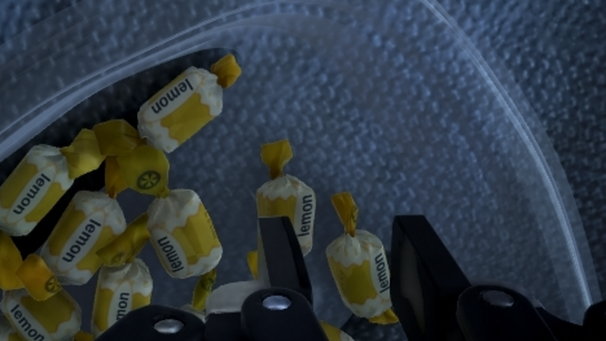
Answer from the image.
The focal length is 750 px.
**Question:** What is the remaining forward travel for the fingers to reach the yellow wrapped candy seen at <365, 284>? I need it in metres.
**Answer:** Approximately 0.040 m.

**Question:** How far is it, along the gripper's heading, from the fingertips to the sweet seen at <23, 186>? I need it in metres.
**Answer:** Around 0.030 m to go.

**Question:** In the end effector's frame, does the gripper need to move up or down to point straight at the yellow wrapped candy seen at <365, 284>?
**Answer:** In gripper coordinates, pointing straight at the yellow wrapped candy seen at <365, 284> requires the gripper to move down.

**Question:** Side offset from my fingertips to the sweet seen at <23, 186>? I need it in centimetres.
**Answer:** Should be 7.7 cm left.

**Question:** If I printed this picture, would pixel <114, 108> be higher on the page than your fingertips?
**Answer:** Yes.

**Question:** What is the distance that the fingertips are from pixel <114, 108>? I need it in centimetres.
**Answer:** It's 7.3 cm.

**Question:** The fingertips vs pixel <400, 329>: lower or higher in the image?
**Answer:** The fingertips are higher in the image.

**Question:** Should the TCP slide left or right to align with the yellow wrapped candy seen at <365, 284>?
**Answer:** For the yellow wrapped candy seen at <365, 284>, it's right.

